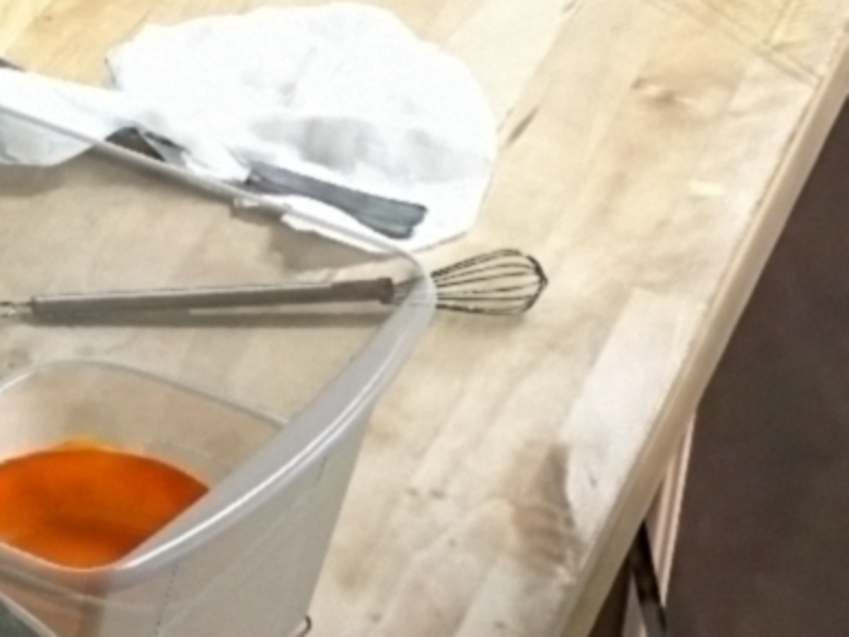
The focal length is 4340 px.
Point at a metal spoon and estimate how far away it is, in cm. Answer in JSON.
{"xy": [386, 213], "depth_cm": 138.4}
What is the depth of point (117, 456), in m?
1.20
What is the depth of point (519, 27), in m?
1.51
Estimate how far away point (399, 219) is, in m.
1.38
